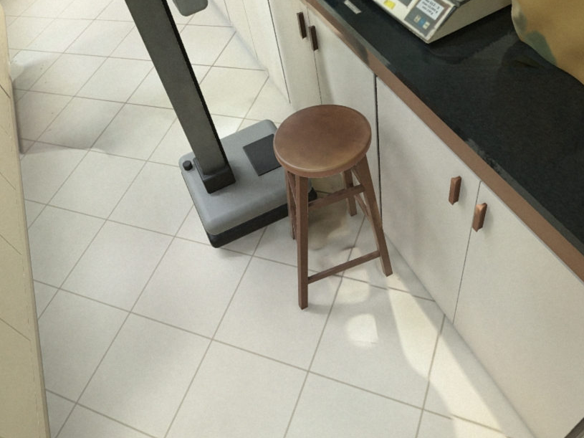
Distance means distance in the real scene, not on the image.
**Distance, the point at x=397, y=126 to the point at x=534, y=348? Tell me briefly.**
Around 2.2 feet.

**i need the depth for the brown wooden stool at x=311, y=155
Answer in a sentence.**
The camera is 4.7 feet from the brown wooden stool at x=311, y=155.

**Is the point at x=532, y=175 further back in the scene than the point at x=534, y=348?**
no

